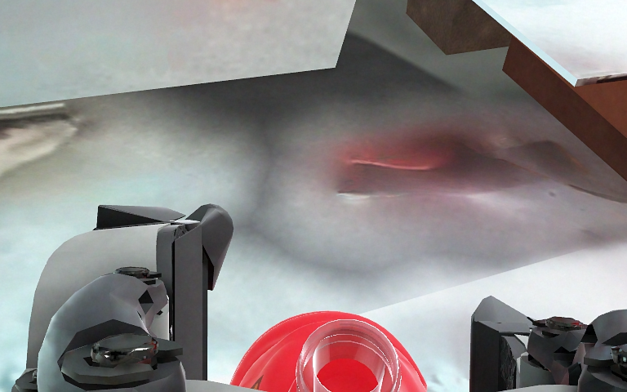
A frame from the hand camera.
<question>Given point (413, 1) and point (49, 64), return the one farther from the camera.</question>
<answer>point (413, 1)</answer>
<question>Given point (90, 52) and point (531, 15), return the one farther from the camera.</question>
<answer>point (90, 52)</answer>
<question>Estimate how far from the lens point (197, 42) is. Measure in metres. Leave out the unit.</question>
<answer>0.462</answer>
<question>what depth is point (229, 4) at
Measure in metres. Leave out the unit.</question>
<answer>0.441</answer>
